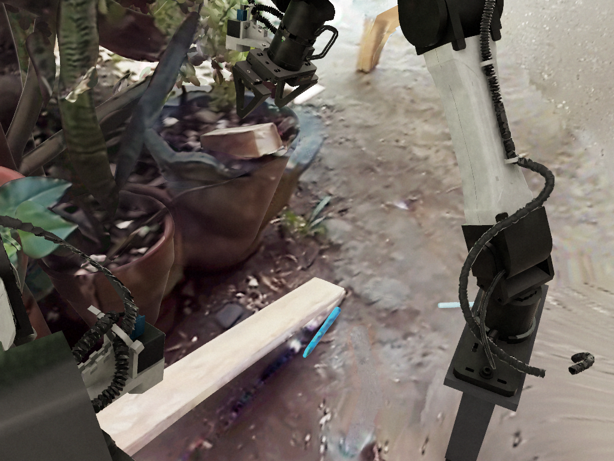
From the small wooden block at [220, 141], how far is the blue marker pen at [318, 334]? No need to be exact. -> 37 cm
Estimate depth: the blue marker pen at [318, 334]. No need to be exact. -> 108 cm
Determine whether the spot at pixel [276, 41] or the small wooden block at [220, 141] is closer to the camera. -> the spot at pixel [276, 41]
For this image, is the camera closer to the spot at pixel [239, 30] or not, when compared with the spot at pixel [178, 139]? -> yes
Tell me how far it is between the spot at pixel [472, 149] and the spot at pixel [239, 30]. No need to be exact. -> 46 cm
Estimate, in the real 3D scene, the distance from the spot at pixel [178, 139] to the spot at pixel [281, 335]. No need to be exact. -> 48 cm
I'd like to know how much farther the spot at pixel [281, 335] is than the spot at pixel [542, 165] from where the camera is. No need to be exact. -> 30 cm
